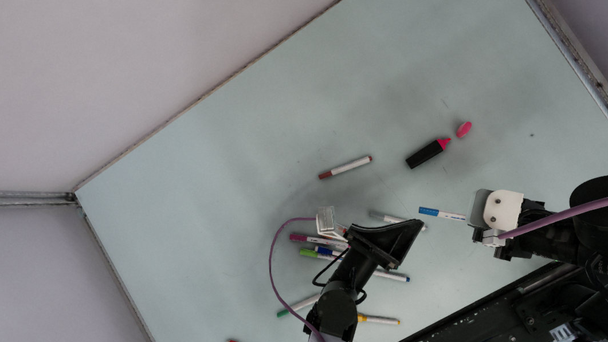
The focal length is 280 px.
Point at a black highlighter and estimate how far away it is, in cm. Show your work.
Location: (412, 162)
Endpoints: (408, 164), (450, 138)
Apparent size = √((450 - 408)² + (164 - 138)²) = 49 px
Physical size ≈ 10.1 cm
Distance = focal length · physical size / apparent size = 280 · 10.1 / 49 = 57.7 cm
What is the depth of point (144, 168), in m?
0.687
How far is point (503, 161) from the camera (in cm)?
57.4
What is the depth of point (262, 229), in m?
0.647
